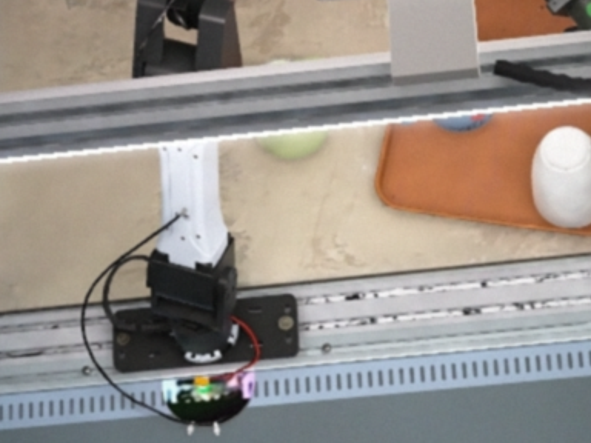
What's the 3D distance the white mug at (580,202) to the point at (316,74)?
=> 3.1 feet
From where this photo was taken, how far away is the white mug at (580,202)?
=> 8.7 feet
Distance from the point at (177,183) to the point at (34,229)?
=> 1.1 feet
Could you estimate how far the point at (177,183) is from the camera?
=> 8.2 feet
What's the depth to the point at (291,263)?
=> 9.0 feet
distance from camera to the point at (316,74)?
=> 5.8 feet
What distance is there between the point at (16,54) and the point at (291,263)?
=> 1.4 feet
Say the depth of the point at (57,302).
=> 9.1 feet
